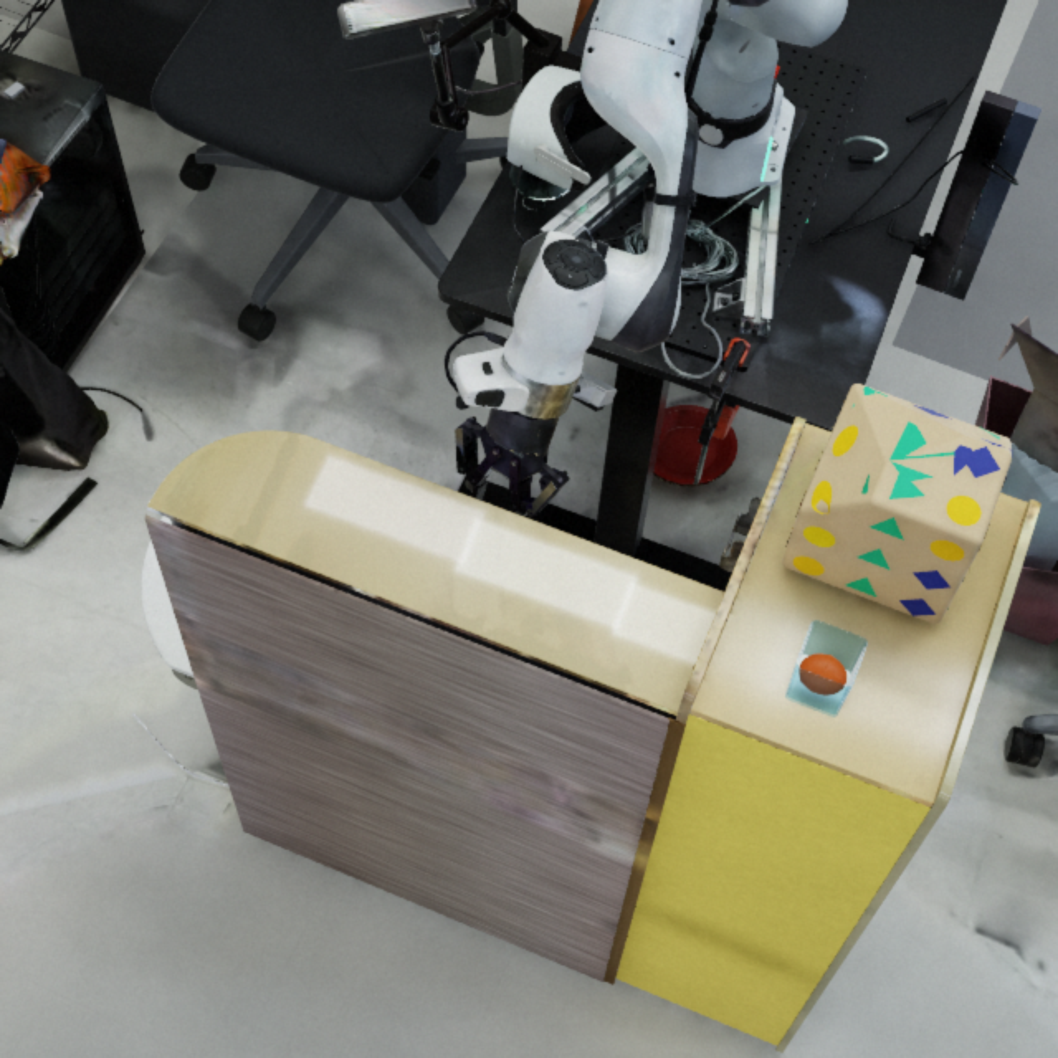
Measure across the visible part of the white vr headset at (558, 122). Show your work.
True size ≈ 16.1 cm
Edge pixels: (541, 178), (574, 71)
Size in pixels = √((574 - 541)² + (178 - 71)²) = 112 px
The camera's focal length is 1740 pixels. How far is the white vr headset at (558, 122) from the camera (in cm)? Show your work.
Distance from the camera = focal length × true size / size in pixels = 1740 × 16.1 / 112 = 250.1 cm
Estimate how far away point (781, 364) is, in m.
2.366
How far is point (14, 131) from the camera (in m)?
2.854
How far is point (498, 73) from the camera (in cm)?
295.9
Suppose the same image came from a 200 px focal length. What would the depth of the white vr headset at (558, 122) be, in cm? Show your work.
Distance from the camera = focal length × true size / size in pixels = 200 × 16.1 / 112 = 28.8 cm
